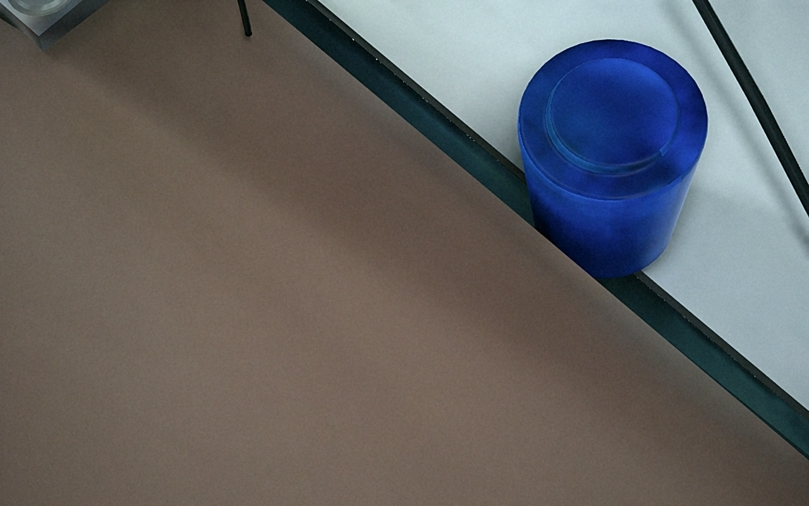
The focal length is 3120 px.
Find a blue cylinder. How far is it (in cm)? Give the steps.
Pixel: (584, 186)
Endpoints: (517, 123), (689, 187)
Apparent size = sqrt((689 - 517)**2 + (187 - 123)**2) = 184 px
Physical size ~ 3.4 cm
Depth = focal length * physical size / apparent size = 3120 * 3.4 / 184 = 57.7 cm
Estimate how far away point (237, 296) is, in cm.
57.7
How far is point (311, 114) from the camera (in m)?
0.59
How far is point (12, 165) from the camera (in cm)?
59.5
